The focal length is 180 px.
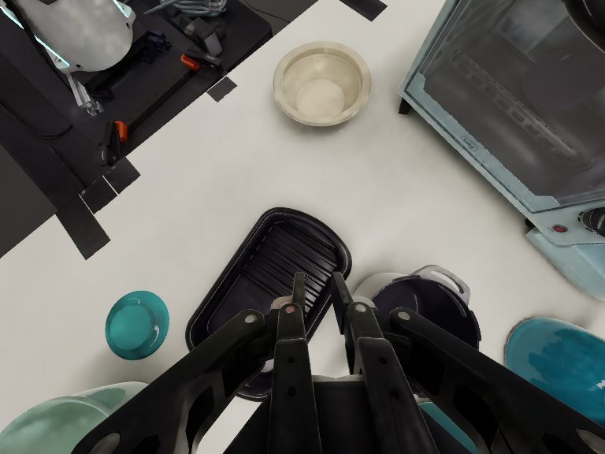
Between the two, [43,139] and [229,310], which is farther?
[43,139]

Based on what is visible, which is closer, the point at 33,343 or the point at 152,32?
the point at 33,343

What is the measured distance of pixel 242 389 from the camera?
0.748 ft

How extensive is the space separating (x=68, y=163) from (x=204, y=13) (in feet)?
1.446

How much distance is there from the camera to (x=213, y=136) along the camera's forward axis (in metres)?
0.319

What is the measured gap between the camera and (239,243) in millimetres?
288

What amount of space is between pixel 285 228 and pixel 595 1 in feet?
1.023

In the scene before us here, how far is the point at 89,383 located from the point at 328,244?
16.22 inches

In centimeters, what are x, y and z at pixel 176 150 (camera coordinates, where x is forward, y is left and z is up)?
(31.7, 22.5, 13.7)

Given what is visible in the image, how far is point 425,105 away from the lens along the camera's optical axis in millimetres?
263

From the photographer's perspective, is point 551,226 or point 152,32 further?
point 152,32

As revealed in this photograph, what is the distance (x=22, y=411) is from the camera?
10.31 inches

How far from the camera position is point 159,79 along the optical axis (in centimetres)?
37.8

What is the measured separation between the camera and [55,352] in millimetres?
273

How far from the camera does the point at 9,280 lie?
0.292 m

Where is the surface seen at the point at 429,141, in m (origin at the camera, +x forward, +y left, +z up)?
(0.302, -0.217, 0.146)

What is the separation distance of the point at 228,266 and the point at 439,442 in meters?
0.250
